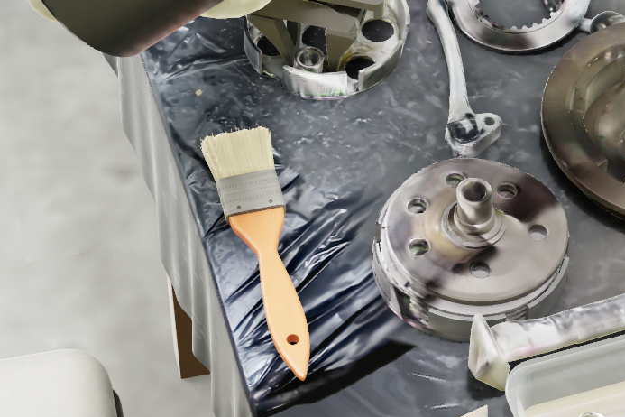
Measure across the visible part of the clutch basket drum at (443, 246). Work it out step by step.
Physical size ≈ 11.9 cm
Edges: (374, 238), (569, 262)
Size in the image = √((569 − 374)² + (262 − 238)²) = 196 px
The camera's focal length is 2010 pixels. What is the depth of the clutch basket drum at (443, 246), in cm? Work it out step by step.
Depth = focal length × physical size / size in the image = 2010 × 11.9 / 196 = 122.0 cm
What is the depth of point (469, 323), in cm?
117.1
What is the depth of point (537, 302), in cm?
117.7
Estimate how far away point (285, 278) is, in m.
1.202
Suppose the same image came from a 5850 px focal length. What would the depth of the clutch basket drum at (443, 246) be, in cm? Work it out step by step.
Depth = focal length × physical size / size in the image = 5850 × 11.9 / 196 = 355.2 cm
